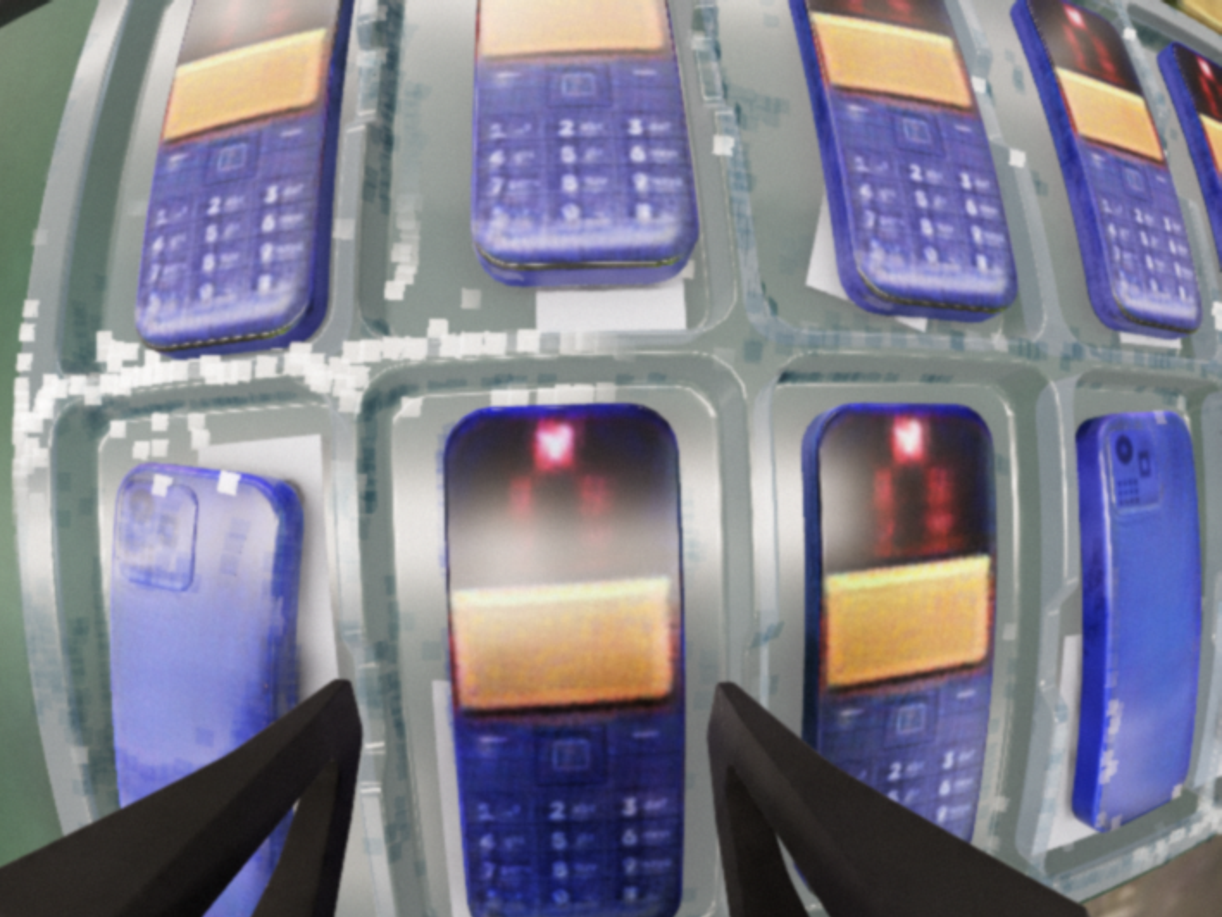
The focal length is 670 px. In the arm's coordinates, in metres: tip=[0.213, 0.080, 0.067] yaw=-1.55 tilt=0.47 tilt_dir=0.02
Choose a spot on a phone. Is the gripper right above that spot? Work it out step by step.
Phone: pixel (935, 642)
Where the gripper would land: (537, 673)
Offset right in the picture ≈ 0.096 m
Offset up in the picture ≈ 0.002 m
Picture right, in the arm's axes = (cos(yaw), sin(yaw)) = (cos(-1.55), sin(-1.55)) = (0.021, -1.000)
Picture up, in the arm's axes = (-sin(yaw), cos(yaw)) = (1.000, 0.021)
Move = offset right × picture right + offset up × picture up = 0.096 × (0.021, -1.000) + 0.002 × (1.000, 0.021) = (0.004, -0.096) m
New position = tip + move = (0.213, 0.080) + (0.004, -0.096) = (0.217, -0.016) m
Distance to move = √(0.004² + (-0.096)²) = 0.096 m
Lined up (within 0.02 m)? 0.096 ≥ 0.02, so no
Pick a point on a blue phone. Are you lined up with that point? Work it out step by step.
Blue phone: pixel (895, 237)
Where the gripper would land: (537, 673)
Offset right in the picture ≈ 0.087 m
Offset up in the picture ≈ 0.101 m
Picture right, in the arm's axes = (cos(yaw), sin(yaw)) = (cos(-1.55), sin(-1.55)) = (0.021, -1.000)
Picture up, in the arm's axes = (-sin(yaw), cos(yaw)) = (1.000, 0.021)
Move = offset right × picture right + offset up × picture up = 0.087 × (0.021, -1.000) + 0.101 × (1.000, 0.021) = (0.103, -0.085) m
New position = tip + move = (0.213, 0.080) + (0.103, -0.085) = (0.316, -0.005) m
Distance to move = √(0.103² + (-0.085)²) = 0.134 m
Lined up (within 0.02 m)? 0.134 ≥ 0.02, so no
